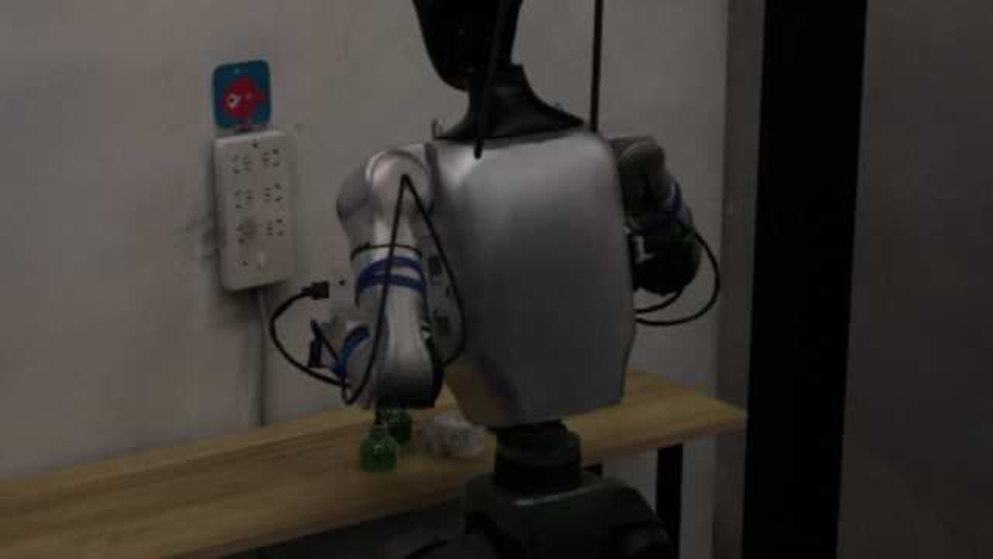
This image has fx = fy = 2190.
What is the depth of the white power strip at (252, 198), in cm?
259.1
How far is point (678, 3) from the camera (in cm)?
288.0
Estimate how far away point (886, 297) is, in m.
2.886
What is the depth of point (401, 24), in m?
2.631
